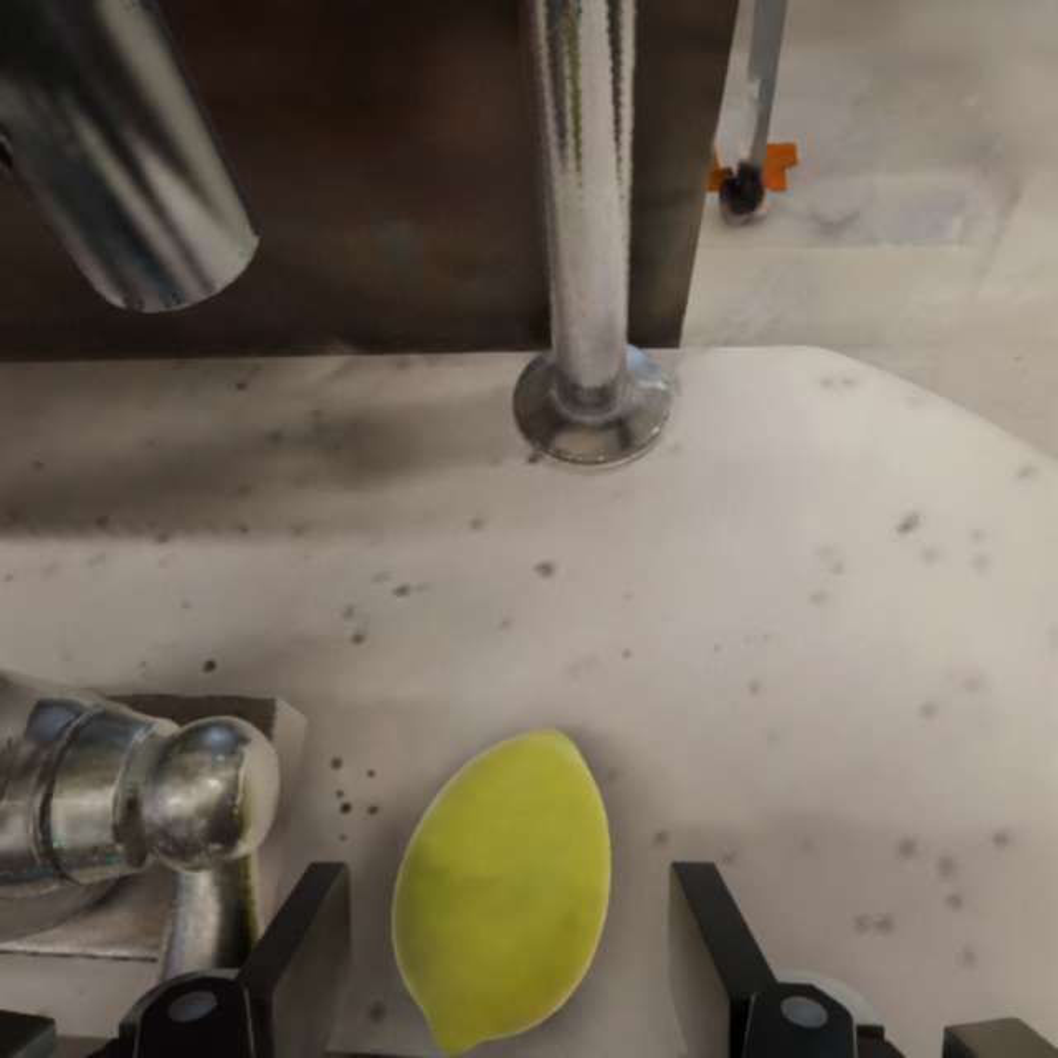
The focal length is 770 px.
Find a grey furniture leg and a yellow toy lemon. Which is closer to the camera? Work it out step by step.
Grey furniture leg: pixel (756, 194), depth ≈ 97.6 cm
Yellow toy lemon: pixel (476, 929), depth ≈ 12.6 cm
Depths: 12.6 < 97.6
Closer to the camera: yellow toy lemon
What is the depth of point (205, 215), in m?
0.074
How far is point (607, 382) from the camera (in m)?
0.196
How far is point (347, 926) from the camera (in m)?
0.126
